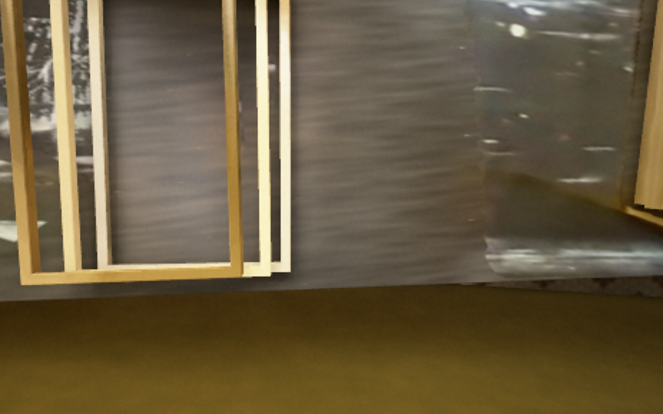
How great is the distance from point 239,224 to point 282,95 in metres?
0.15

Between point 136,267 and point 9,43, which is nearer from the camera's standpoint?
point 9,43

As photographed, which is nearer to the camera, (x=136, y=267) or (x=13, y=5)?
(x=13, y=5)

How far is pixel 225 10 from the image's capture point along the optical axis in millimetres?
431

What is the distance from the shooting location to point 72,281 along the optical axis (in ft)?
1.43

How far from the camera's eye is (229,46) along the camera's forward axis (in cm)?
43.3

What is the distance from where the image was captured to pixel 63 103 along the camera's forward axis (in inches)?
17.57

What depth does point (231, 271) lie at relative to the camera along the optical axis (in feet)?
1.48

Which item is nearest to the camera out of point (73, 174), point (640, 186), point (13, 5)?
point (13, 5)

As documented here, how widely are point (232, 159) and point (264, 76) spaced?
94 millimetres

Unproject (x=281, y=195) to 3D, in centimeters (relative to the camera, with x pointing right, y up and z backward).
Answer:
(-5.5, 1.2, -50.1)

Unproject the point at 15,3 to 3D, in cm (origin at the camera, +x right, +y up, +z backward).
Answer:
(-28.6, 18.4, -41.5)

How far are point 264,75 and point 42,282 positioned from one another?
29.3 cm

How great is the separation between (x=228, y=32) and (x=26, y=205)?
0.815 ft

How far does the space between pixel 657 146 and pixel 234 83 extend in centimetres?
49.0

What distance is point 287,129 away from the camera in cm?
49.6

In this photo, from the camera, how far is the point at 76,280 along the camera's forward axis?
435 mm

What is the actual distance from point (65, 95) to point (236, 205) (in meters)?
0.20

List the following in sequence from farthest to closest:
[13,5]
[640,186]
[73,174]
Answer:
[640,186] → [73,174] → [13,5]

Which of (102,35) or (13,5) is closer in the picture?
(13,5)

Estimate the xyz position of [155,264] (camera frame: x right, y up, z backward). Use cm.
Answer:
(-19.2, -6.3, -49.6)

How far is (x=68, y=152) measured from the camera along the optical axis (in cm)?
45.0

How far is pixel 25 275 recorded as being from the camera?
0.43m
